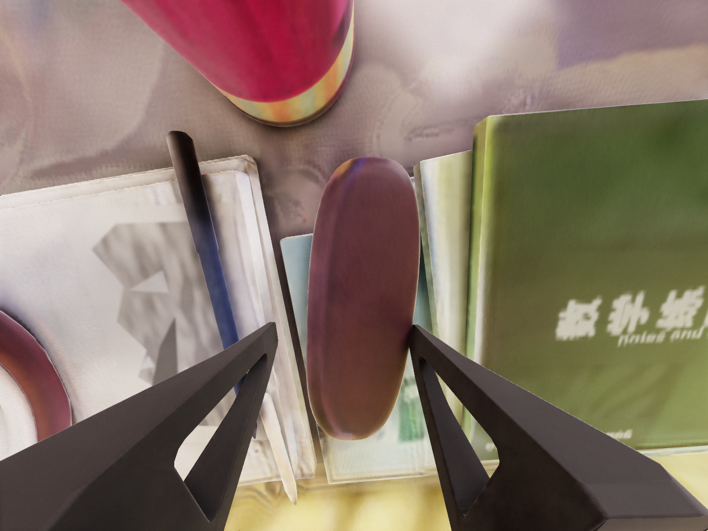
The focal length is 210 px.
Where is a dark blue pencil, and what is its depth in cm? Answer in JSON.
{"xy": [192, 175], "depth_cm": 8.9}
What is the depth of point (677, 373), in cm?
12.2
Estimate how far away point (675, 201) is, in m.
0.10
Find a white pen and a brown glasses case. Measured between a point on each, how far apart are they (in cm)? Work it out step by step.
White pen: pixel (265, 413), depth ≈ 12.2 cm
Brown glasses case: pixel (371, 207), depth ≈ 8.7 cm
Offset in the image plane ≈ 12.4 cm
Depth offset = 12.2 − 8.7 = 3.5 cm
Distance = √(offset in the image plane² + depth offset²) = √(12.4² + 3.5²) = 12.9 cm
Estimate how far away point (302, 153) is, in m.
0.12
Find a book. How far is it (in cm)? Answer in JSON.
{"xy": [446, 282], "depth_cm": 11.7}
